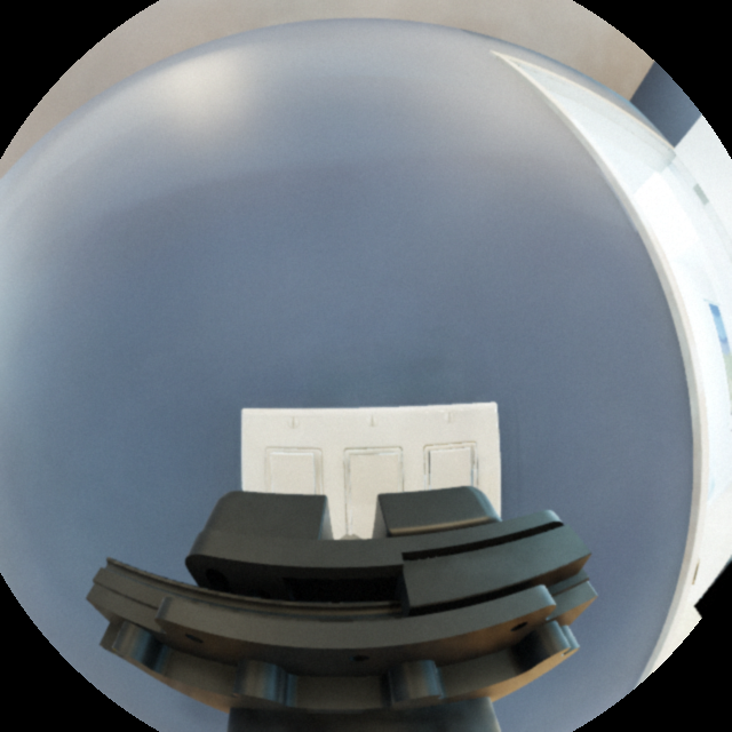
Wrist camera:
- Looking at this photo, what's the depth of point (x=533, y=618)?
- 2.2 centimetres
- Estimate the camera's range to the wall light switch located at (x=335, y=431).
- 16.3 centimetres
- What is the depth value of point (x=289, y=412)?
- 16.6 centimetres
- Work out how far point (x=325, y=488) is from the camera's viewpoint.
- 15.5 centimetres
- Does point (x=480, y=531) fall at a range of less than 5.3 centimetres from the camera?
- yes
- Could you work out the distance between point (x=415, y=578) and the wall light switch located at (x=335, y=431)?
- 13.5 centimetres
